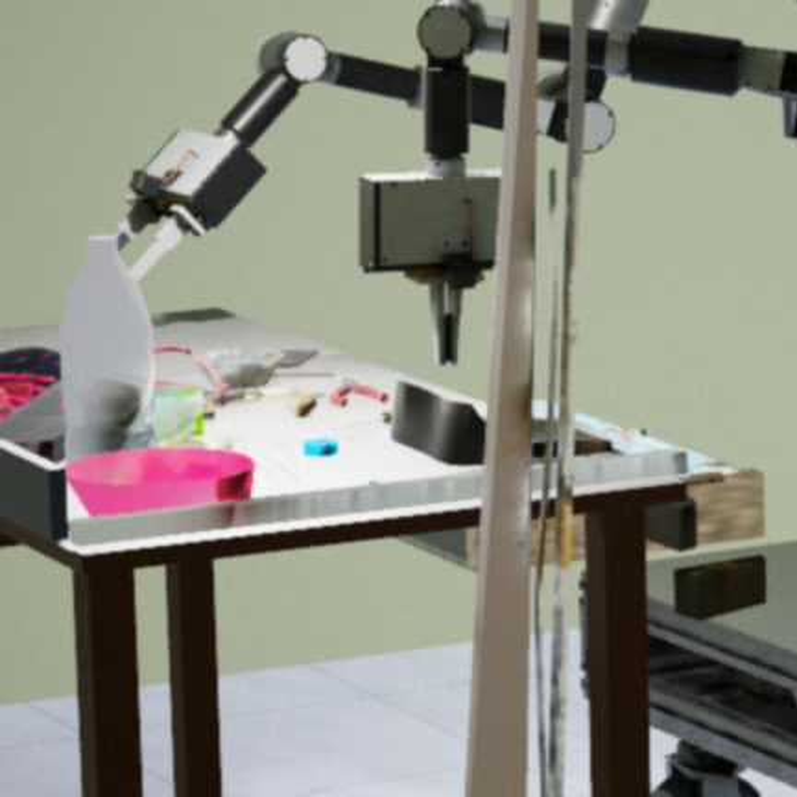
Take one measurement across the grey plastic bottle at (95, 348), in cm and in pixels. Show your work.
Physical size ≈ 8.0 cm
Edge pixels: (60, 350), (152, 346)
Size in pixels = √((152 − 60)² + (350 − 346)²) = 92 px
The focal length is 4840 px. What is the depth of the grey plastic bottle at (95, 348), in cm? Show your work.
Depth = focal length × physical size / size in pixels = 4840 × 8.0 / 92 = 420.9 cm
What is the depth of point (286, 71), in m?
5.067
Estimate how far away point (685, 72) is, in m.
4.368
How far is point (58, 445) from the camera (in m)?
4.322
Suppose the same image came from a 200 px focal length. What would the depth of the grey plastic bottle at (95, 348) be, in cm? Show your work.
Depth = focal length × physical size / size in pixels = 200 × 8.0 / 92 = 17.4 cm
